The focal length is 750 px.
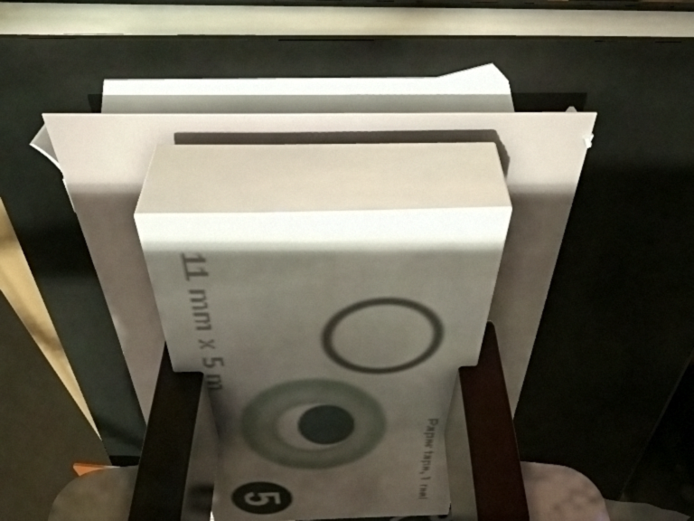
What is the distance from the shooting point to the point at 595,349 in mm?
171

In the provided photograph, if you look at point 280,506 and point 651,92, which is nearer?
point 651,92

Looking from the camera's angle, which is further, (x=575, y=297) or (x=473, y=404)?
(x=575, y=297)

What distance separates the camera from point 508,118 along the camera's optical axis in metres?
0.112

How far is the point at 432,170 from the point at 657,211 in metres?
0.063

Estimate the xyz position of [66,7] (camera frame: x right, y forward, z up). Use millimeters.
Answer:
(-47, 126, 43)

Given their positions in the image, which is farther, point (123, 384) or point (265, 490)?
point (123, 384)

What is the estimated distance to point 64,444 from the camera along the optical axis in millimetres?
443

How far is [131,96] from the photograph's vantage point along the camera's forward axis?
4.84 inches

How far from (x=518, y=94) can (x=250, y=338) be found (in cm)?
6.0

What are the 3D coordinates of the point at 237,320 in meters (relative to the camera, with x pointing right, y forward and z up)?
(-0.016, 0.110, -0.009)

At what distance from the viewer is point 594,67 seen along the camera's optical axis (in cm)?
12.1

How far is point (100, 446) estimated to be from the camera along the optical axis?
0.490m

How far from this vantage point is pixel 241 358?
11.6 centimetres

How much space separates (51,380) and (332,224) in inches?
15.13

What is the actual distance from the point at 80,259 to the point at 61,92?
39 mm

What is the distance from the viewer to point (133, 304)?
0.461ft

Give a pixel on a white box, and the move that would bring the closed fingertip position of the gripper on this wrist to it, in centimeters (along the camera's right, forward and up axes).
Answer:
(389, 275), offset (0.9, -3.1, 1.4)
